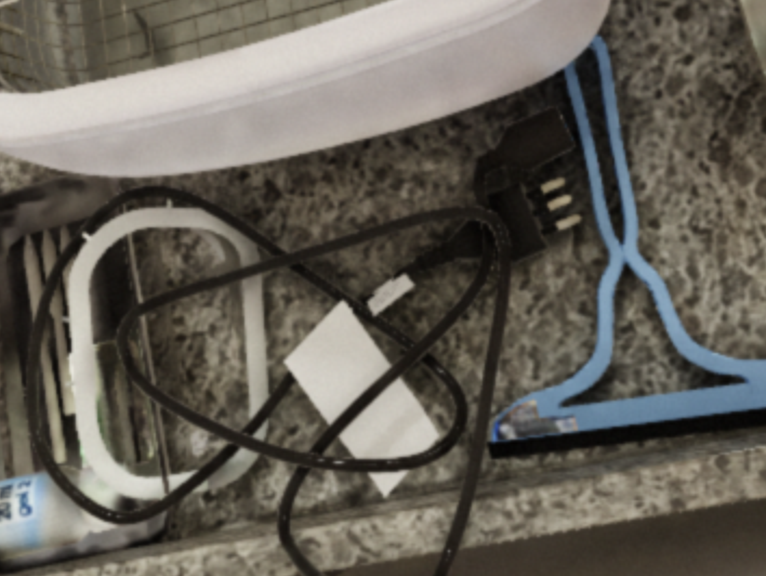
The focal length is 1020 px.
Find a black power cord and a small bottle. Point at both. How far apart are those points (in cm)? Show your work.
Black power cord: at (304, 566), depth ≈ 40.8 cm
Small bottle: at (37, 527), depth ≈ 47.9 cm
Gap across the image ≈ 12.8 cm
Depth gap = 47.9 - 40.8 = 7.1 cm
Total distance = √(gap across the image² + depth gap²) = √(12.8² + 7.1²) = 14.6 cm
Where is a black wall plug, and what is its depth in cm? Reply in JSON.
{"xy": [531, 234], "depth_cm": 46.7}
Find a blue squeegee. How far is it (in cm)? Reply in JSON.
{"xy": [537, 432], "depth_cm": 46.0}
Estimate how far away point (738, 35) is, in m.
0.48
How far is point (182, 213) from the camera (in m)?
0.51
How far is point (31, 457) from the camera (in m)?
0.54
